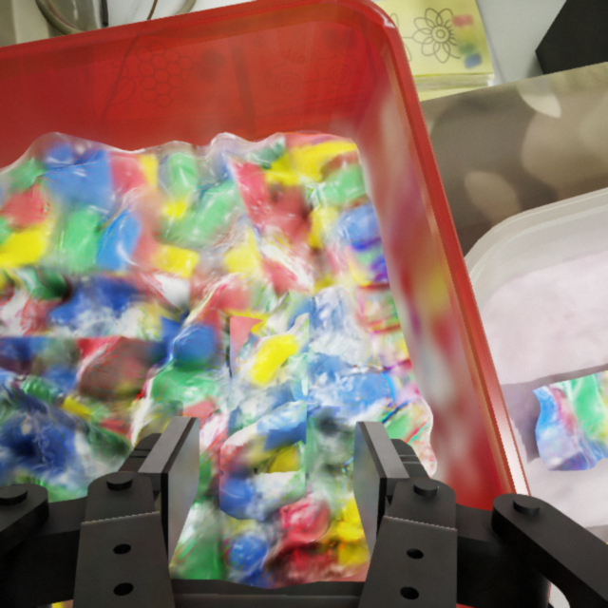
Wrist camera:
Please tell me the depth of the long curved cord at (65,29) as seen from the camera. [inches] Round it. 18in
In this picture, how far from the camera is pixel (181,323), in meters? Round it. 0.20m
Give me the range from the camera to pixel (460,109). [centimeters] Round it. 23cm
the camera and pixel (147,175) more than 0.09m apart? yes
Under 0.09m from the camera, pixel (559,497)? no
